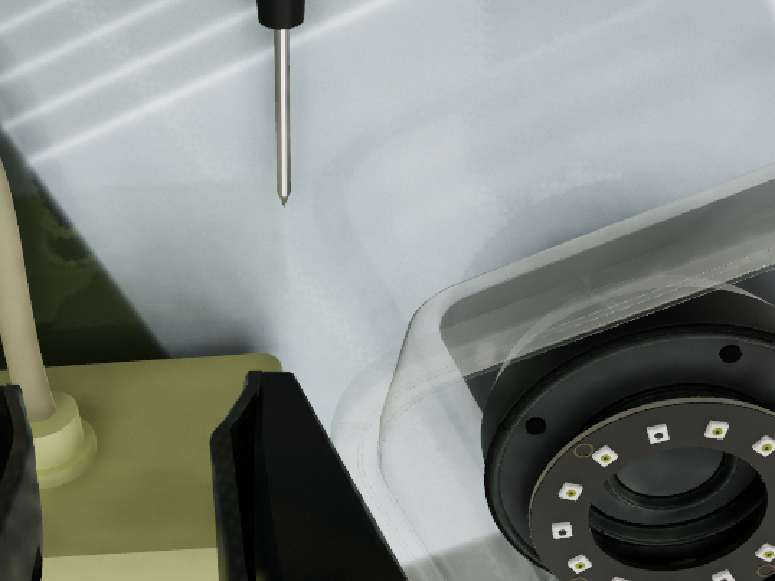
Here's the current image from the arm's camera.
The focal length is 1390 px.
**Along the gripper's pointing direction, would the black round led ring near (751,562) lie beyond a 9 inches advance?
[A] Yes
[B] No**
B

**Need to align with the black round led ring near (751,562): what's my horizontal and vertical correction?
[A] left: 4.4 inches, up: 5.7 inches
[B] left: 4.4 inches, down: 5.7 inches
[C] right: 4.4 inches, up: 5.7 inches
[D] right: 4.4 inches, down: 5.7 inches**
D

